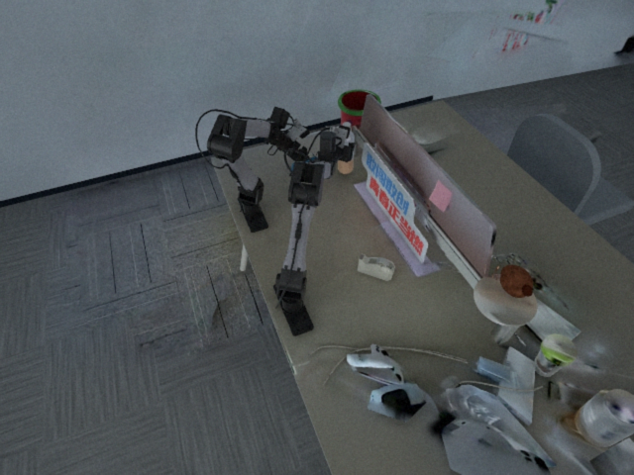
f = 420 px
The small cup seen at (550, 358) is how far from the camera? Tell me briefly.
Looks like 1.09 metres.

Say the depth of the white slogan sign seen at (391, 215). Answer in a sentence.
It's about 1.55 metres away.

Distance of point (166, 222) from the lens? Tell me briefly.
Close to 2.65 metres.

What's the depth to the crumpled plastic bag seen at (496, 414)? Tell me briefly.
1.08 metres, roughly.

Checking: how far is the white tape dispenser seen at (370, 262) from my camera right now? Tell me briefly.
Looks like 1.43 metres.

